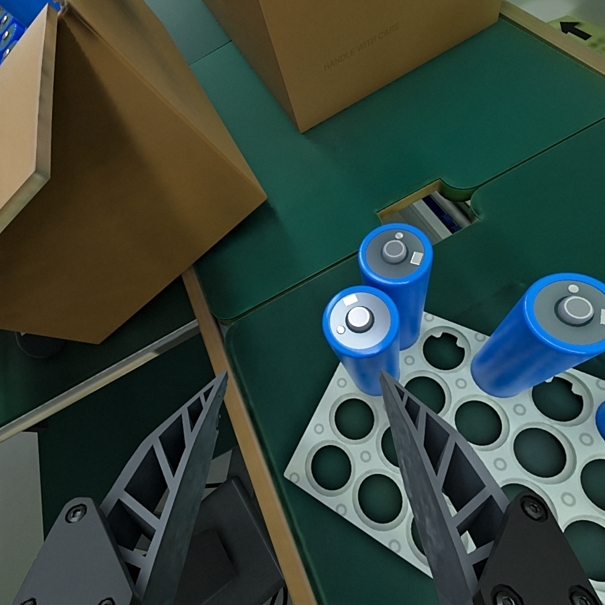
Q1. How far is the blue cylindrical battery at pixel <367, 346> from me, looking through this camera?
A. 573 millimeters
B. 94 millimeters
C. 172 millimeters
D. 314 millimeters
A1. C. 172 millimeters

Q2. How far from the camera would you say pixel <251, 200> is?
A. 364 millimeters
B. 231 millimeters
A2. A. 364 millimeters

Q3. Find the depth of pixel <221, 158>.
A. 195 millimeters
B. 310 millimeters
C. 495 millimeters
D. 122 millimeters
A3. B. 310 millimeters

Q4. what is distance of pixel <469, 185> to the camera
A. 40 millimeters
B. 173 millimeters
C. 84 millimeters
D. 359 millimeters
A4. D. 359 millimeters

Q5. Which would the camera see as farther away: pixel <451, 530> or pixel <178, 244>?
A. pixel <451, 530>
B. pixel <178, 244>
A5. B. pixel <178, 244>

Q6. Tell me how much more distant pixel <363, 178> is than pixel <493, 220>.
A. 93 millimeters
B. 143 millimeters
C. 61 millimeters
A6. C. 61 millimeters

Q7. What is the Euclidean distance between pixel <493, 220> and the blue cylindrical battery at pixel <367, 346>?
A. 251 millimeters
B. 522 millimeters
C. 58 millimeters
D. 121 millimeters
A7. A. 251 millimeters

